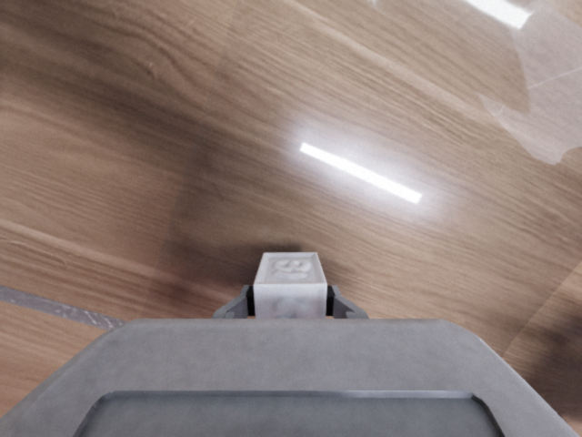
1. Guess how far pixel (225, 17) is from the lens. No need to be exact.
I'd say 15 centimetres.
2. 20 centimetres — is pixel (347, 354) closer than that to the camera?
yes
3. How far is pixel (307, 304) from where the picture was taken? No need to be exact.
Roughly 13 centimetres from the viewpoint.
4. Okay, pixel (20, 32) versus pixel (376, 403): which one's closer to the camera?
Going with pixel (376, 403).
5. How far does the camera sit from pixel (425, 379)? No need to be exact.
Around 7 centimetres.
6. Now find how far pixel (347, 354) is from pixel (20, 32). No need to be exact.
approx 33 centimetres
